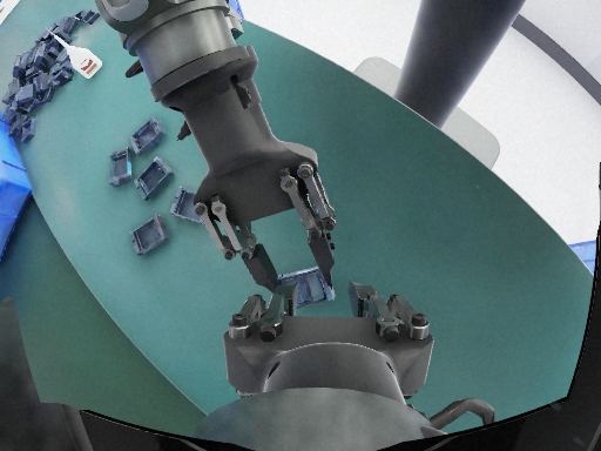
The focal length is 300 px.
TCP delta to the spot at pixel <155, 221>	Left by 7.3 inches, up by 1.7 inches and forward by 2.8 inches
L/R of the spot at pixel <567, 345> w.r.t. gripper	Right
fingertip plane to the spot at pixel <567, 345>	0.6 inches
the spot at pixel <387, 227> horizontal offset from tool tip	Right by 2.6 inches
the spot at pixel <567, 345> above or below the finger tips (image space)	Below
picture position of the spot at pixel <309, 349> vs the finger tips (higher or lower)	Lower
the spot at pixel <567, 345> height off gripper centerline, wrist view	Down by 4.1 inches
